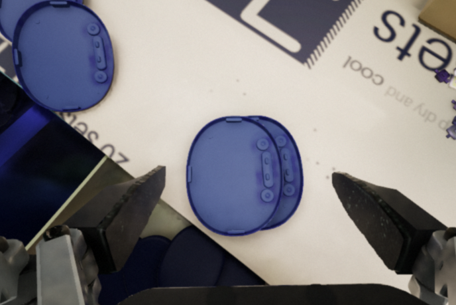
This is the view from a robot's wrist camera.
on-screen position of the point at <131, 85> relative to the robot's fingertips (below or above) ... above
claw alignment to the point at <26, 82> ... left: 15.8 centimeters / up: 4.7 centimeters
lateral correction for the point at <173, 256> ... left
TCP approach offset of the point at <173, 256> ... 4.8 centimeters
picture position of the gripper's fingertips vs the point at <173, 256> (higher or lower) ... higher
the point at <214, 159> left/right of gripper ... left
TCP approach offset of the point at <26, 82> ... 4.5 centimeters
